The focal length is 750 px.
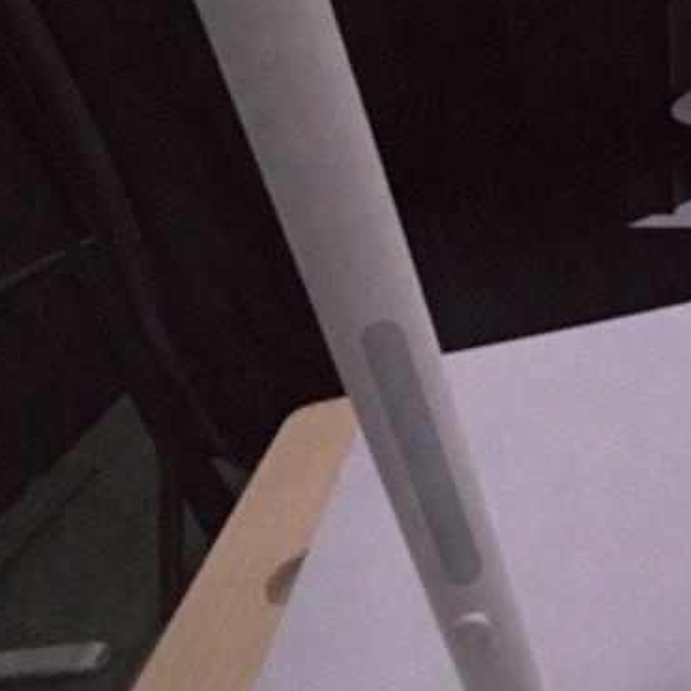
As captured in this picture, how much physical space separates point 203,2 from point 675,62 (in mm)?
91

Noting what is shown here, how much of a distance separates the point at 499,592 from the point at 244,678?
289mm

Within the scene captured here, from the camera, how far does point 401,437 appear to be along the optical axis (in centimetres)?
15.1

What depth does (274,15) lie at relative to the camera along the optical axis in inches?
4.88

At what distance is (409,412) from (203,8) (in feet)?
0.260

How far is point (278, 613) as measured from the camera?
1.486ft

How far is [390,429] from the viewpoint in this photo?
0.151 m

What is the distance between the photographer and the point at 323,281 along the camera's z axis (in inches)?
5.57

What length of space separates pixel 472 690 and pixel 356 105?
14.0 centimetres

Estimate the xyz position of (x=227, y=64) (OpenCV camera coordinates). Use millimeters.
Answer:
(-19, -46, 131)

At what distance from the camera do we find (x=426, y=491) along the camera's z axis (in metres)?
0.156

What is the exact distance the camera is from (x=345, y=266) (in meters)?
0.139

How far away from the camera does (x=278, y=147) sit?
0.132 m

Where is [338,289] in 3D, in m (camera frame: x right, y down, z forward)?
(-0.001, -0.010, 0.141)

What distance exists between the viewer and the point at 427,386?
14.9 centimetres

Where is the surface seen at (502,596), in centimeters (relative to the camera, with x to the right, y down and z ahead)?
(3.7, 5.9, 17.0)
